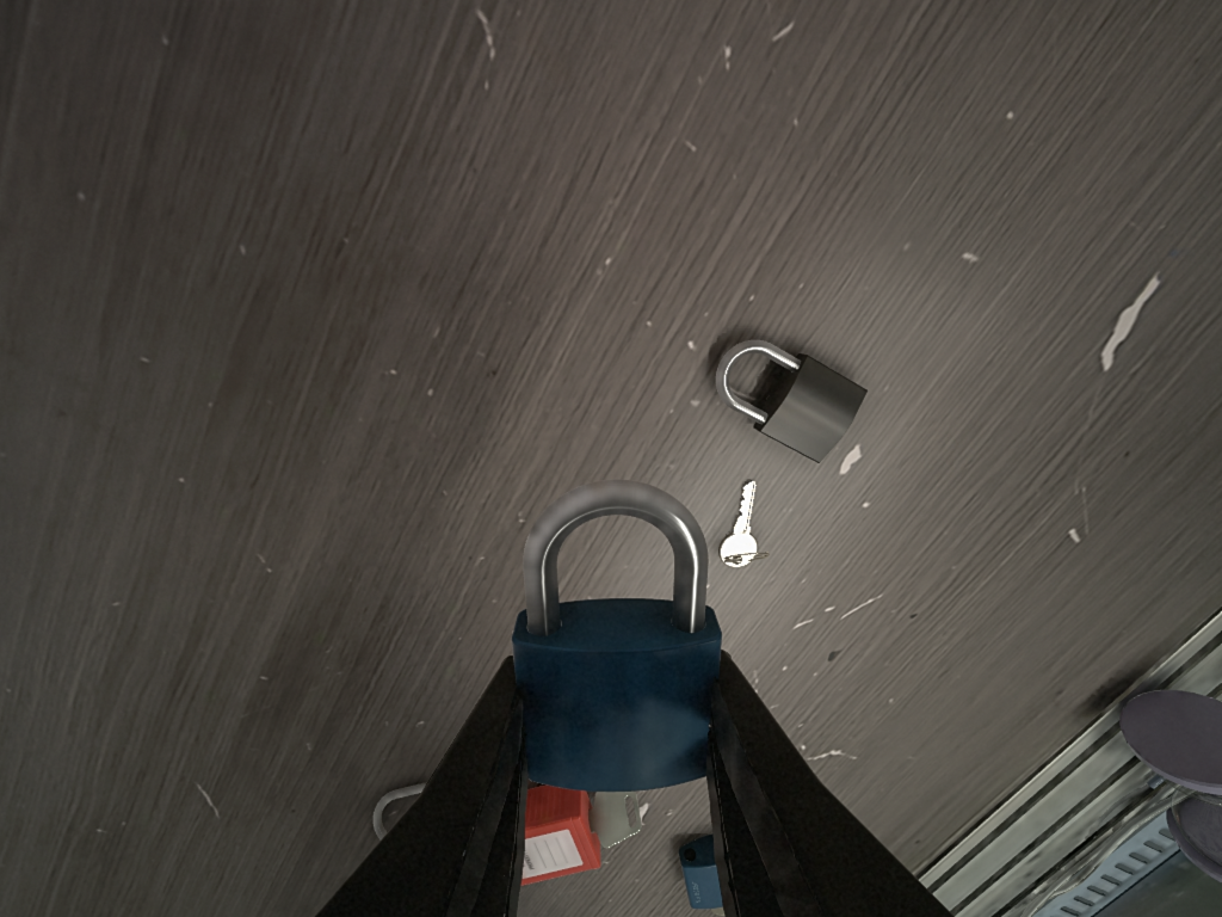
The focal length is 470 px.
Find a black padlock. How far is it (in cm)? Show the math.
Position in the image: (789, 416)
Edge pixels: (722, 358), (847, 429)
Apparent size = sqrt((847 - 722)**2 + (429 - 358)**2) = 144 px
Real size ~ 5.3 cm
Depth = focal length * real size / apparent size = 470 * 5.3 / 144 = 17.3 cm
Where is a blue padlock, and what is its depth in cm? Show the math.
Position in the image: (640, 684)
Edge pixels: (512, 635), (721, 635)
Apparent size = 721 - 512 = 209 px
Real size ~ 3.7 cm
Depth = focal length * real size / apparent size = 470 * 3.7 / 209 = 8.3 cm
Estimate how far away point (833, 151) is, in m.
0.153
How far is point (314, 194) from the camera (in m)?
0.148
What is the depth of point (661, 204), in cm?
15.5
